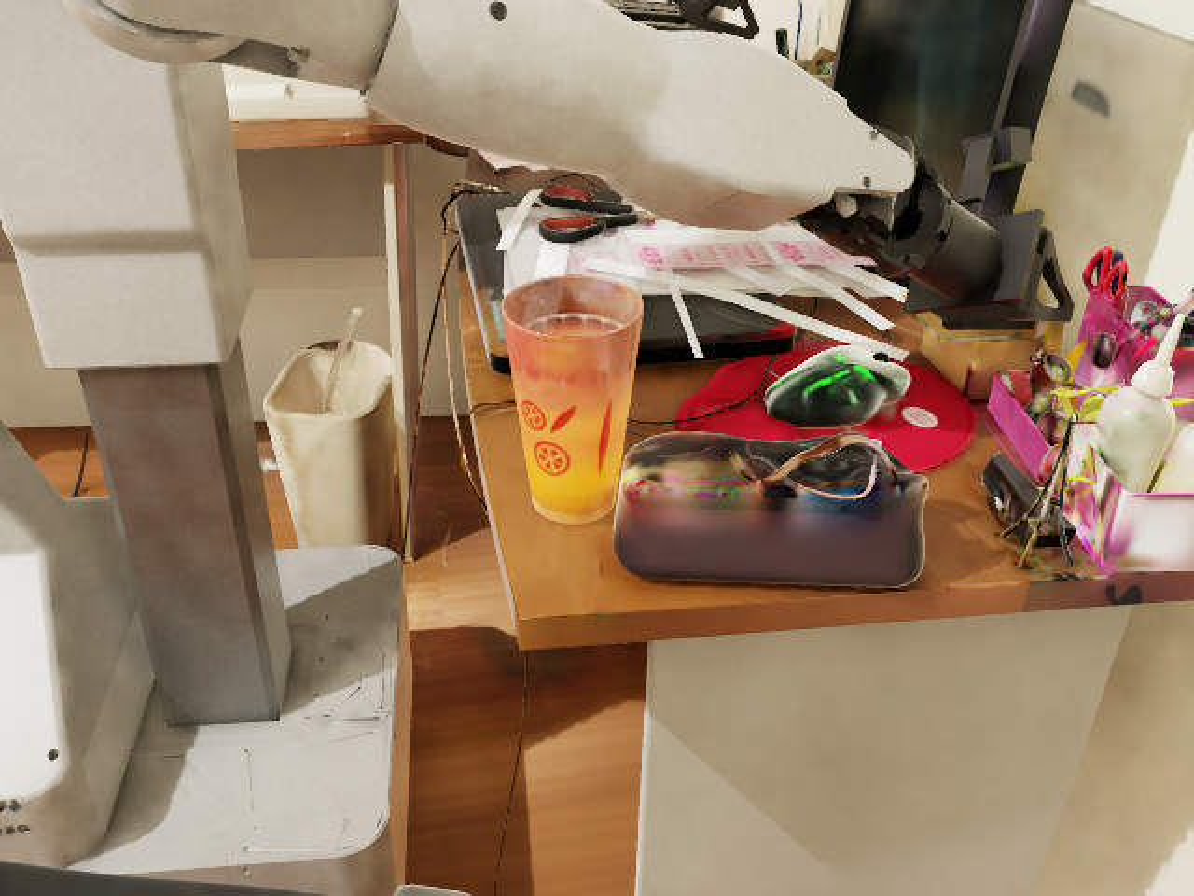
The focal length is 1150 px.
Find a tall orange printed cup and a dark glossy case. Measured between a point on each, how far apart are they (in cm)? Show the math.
Tall orange printed cup: pixel (579, 467), depth ≈ 71.8 cm
Dark glossy case: pixel (810, 490), depth ≈ 66.1 cm
Gap across the image ≈ 13.4 cm
Depth gap = 71.8 - 66.1 = 5.7 cm
Total distance = √(gap across the image² + depth gap²) = √(13.4² + 5.7²) = 14.6 cm
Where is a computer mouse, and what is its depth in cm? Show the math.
Position in the image: (838, 381)
Opposite edges: (813, 355), (860, 425)
Span in pixels = √((860 - 813)² + (425 - 355)²) = 84 px
Actual span ≈ 6.4 cm
Depth = focal length × actual span / span in pixels = 1150 × 6.4 / 84 = 87.6 cm
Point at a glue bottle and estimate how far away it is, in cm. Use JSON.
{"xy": [1138, 445], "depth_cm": 71.0}
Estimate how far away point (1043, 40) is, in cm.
82.7
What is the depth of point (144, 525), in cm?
111.1
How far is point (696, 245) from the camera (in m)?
1.06
